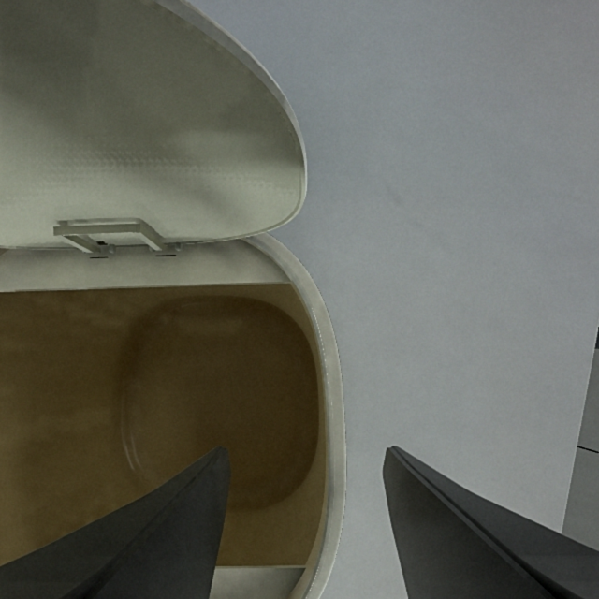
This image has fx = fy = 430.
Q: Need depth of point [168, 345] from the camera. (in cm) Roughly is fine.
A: ~27 centimeters.
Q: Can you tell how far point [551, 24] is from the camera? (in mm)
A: ~301 millimeters.
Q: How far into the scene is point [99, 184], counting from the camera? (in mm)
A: ~95 millimeters.
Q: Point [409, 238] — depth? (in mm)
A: ~279 millimeters.
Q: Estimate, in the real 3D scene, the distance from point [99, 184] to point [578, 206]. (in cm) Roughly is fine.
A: ~29 centimeters.
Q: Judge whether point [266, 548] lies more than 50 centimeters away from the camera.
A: No.
